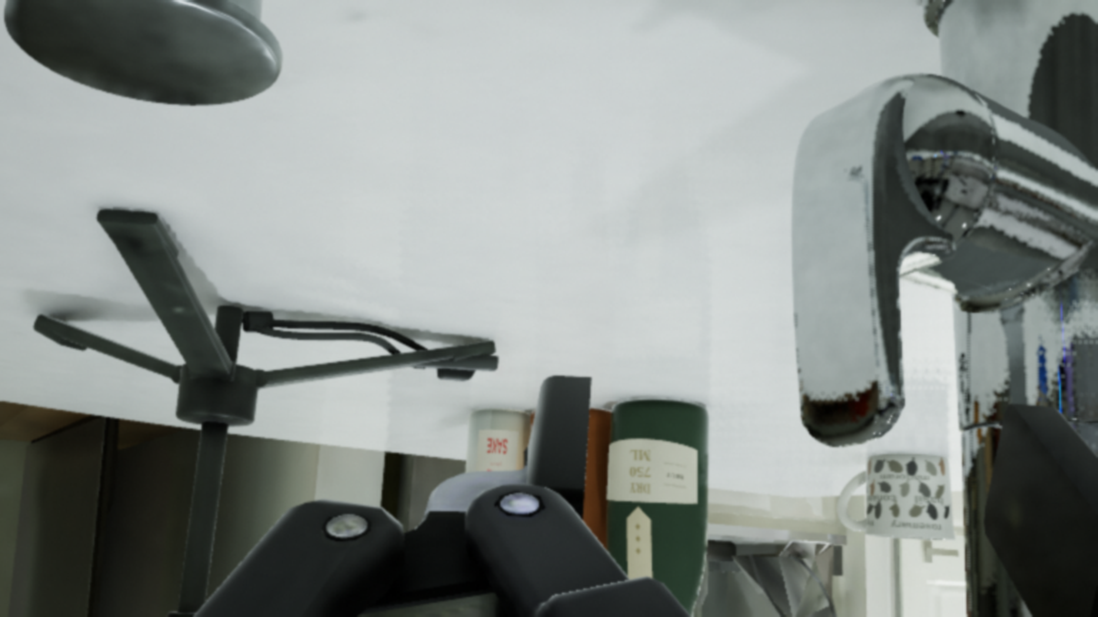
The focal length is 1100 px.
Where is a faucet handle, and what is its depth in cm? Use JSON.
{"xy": [912, 156], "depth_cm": 21.8}
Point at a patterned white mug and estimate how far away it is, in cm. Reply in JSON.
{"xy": [899, 484], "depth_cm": 121.7}
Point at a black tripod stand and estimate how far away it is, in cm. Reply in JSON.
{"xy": [202, 399], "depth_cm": 63.6}
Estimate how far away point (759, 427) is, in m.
1.085
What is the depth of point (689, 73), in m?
0.336
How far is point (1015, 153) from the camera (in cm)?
22.4
